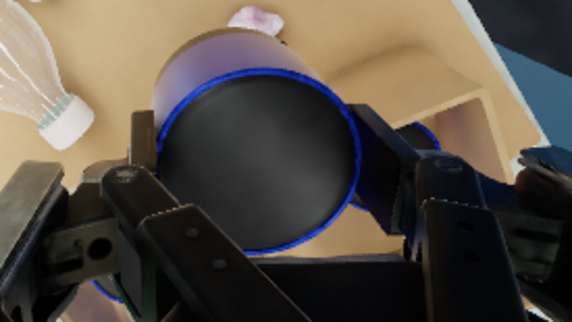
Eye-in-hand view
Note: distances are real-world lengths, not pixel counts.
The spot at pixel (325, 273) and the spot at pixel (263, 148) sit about 0.06 m from each other.
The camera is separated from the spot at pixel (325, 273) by 0.10 m.
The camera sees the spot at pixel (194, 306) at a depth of 0.08 m.
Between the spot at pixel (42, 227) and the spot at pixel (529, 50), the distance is 0.71 m.
